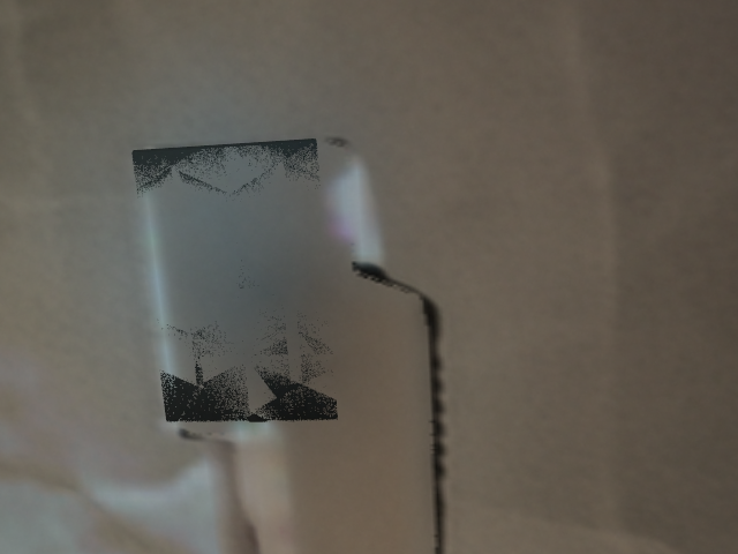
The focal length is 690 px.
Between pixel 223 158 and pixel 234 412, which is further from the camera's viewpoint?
pixel 234 412

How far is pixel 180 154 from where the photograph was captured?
27.2 cm

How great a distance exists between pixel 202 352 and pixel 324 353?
52 millimetres

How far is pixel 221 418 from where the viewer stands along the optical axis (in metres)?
0.293

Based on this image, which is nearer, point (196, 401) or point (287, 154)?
point (287, 154)

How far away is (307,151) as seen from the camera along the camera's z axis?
26.6 cm

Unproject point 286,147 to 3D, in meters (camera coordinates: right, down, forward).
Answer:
(-0.032, -0.050, 0.266)

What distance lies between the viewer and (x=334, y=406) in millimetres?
286

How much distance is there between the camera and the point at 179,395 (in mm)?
293

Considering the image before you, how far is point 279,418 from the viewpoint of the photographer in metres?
0.290

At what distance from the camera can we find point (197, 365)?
0.290 meters

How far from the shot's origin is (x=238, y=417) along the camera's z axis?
0.958ft

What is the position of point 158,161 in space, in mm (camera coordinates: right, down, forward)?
(-83, -46, 274)

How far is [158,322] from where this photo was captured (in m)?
0.288

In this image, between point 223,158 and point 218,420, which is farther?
point 218,420

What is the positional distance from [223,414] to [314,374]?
44mm

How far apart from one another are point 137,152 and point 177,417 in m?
0.111

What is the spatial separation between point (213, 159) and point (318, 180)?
1.66 inches

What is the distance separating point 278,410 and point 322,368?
2.7cm

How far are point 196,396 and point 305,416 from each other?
0.047 m

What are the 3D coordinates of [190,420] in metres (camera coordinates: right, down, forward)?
(-0.076, 0.061, 0.295)
